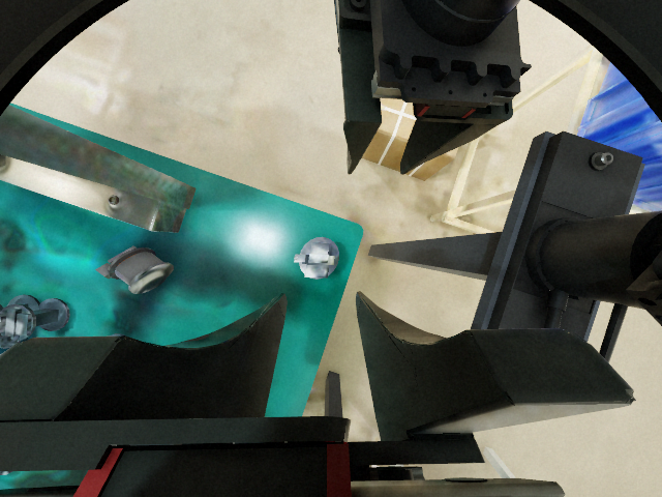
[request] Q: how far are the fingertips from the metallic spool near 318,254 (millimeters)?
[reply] About 29 mm
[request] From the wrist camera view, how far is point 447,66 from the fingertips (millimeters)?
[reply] About 140 mm
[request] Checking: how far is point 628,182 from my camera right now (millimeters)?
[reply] About 172 mm
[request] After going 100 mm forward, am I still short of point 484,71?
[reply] No
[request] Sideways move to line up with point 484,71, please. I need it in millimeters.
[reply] 83 mm to the right
